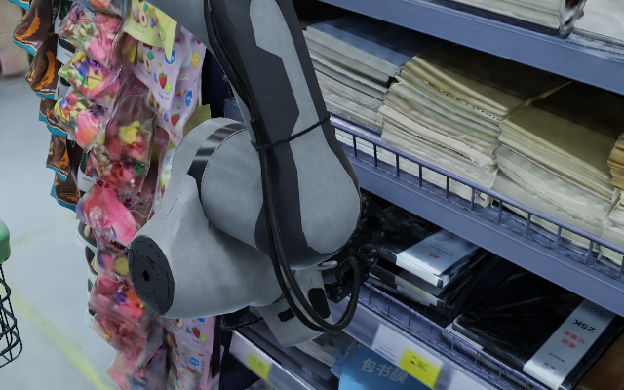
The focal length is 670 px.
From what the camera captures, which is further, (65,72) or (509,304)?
(65,72)

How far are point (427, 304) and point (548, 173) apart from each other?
23.4 centimetres

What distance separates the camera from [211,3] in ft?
1.443

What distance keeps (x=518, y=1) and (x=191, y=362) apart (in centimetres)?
81.1

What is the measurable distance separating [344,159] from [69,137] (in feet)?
2.446

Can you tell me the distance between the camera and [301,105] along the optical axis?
48.9 cm

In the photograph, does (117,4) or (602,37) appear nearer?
(602,37)

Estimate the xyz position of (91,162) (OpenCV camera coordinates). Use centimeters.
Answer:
(-34.7, -5.1, 105.8)

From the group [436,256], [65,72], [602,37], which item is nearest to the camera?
[602,37]

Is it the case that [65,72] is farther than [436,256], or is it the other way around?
[65,72]

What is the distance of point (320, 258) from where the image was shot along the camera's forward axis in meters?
0.535

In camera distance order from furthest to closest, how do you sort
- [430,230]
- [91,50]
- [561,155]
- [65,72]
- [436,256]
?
[65,72]
[91,50]
[430,230]
[436,256]
[561,155]

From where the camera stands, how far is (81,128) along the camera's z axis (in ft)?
3.212

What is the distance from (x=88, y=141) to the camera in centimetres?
96.9

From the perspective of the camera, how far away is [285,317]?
26.04 inches

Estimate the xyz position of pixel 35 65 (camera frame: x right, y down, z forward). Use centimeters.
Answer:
(-46.4, -21.7, 113.3)

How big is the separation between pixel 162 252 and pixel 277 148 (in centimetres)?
14.3

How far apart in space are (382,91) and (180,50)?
0.273m

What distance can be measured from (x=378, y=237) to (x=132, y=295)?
0.534 m

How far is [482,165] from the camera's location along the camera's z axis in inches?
26.47

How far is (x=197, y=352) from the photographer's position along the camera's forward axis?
1.122 metres

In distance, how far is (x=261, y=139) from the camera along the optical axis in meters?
0.480

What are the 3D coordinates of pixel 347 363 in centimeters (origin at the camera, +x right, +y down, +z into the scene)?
(5.1, 24.2, 97.1)
